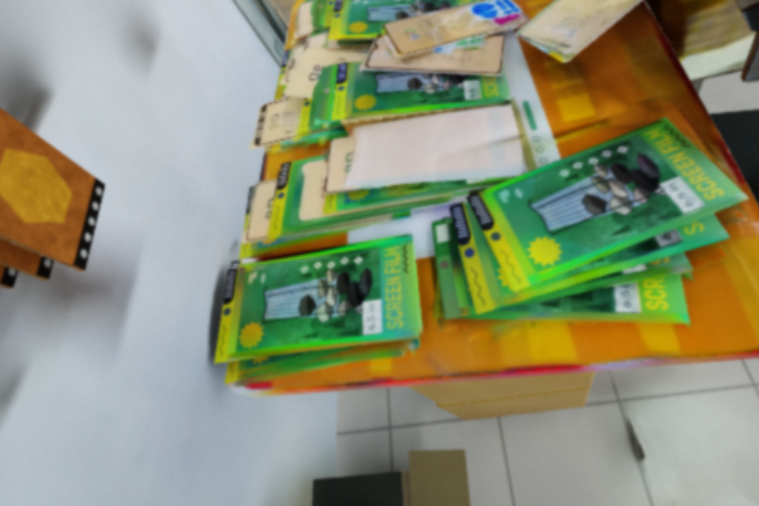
(1) Estimate the actual length of the white sheet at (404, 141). Use centimeters.
Solution: Around 17.0 cm
(2) Is the green package at (378, 273) small enough across to fit a 20 cm opening? (Y/N)
Solution: Y
(3) How far would I have to move to get from the green package at (378, 273) to the white sheet at (404, 141) in a straight line, in centimeters?
Solution: Around 14.3 cm
(4) Which of these is closer to the viewer: the white sheet or the green package at (378, 273)?
Solution: The green package
